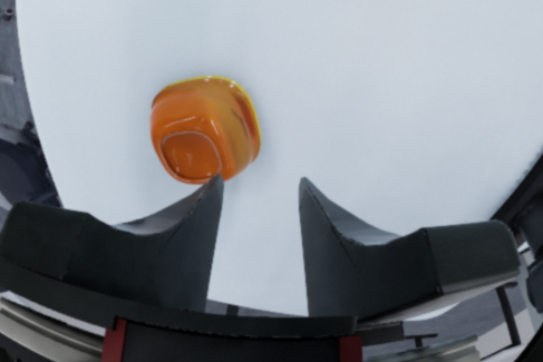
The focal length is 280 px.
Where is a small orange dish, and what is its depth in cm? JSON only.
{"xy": [211, 114], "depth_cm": 19.9}
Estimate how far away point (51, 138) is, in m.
0.28
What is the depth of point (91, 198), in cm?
34.3
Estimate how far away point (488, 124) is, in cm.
21.8
